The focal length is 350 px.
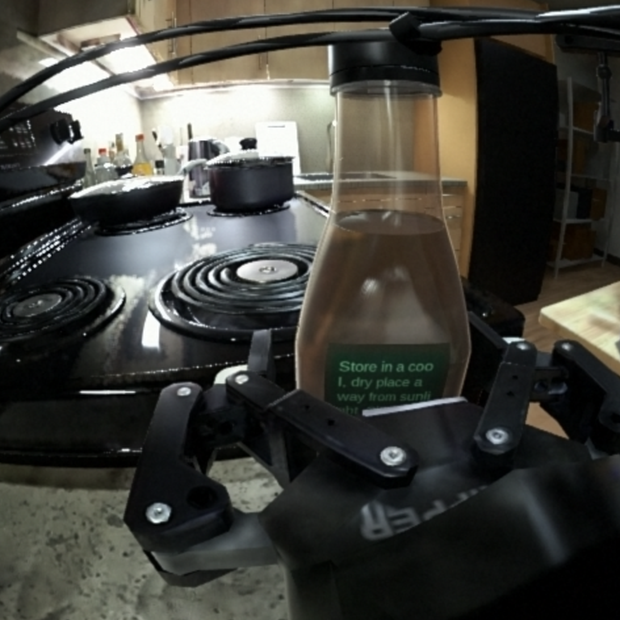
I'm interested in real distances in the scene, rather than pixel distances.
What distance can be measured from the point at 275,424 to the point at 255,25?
114 millimetres

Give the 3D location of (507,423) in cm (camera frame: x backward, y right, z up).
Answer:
(-7.4, 4.8, -2.8)

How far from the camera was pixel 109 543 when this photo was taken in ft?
0.469

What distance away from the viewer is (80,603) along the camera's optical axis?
0.347ft

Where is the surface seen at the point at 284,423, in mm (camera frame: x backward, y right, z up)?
(-87, -6, -29)

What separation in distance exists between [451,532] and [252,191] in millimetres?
660

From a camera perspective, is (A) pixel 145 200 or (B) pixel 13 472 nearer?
(B) pixel 13 472

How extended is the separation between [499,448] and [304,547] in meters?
0.046

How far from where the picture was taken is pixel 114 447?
7.47 inches

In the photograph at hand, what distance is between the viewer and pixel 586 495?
3.4 centimetres

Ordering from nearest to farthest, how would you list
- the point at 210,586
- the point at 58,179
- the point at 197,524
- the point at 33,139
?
the point at 197,524, the point at 210,586, the point at 33,139, the point at 58,179

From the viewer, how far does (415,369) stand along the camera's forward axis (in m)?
0.113

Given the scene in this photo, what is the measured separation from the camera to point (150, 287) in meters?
0.341

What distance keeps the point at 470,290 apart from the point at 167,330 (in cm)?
25.0

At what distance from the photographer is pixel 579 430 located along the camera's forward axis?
0.093 meters

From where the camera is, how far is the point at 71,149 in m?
0.625

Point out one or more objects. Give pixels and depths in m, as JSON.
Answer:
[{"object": "dark pot", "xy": [279, 188], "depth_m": 0.657}, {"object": "frying pan", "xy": [139, 208], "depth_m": 0.585}, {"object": "brown tea bottle", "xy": [365, 283], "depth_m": 0.108}]

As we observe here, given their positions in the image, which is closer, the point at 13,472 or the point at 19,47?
the point at 13,472
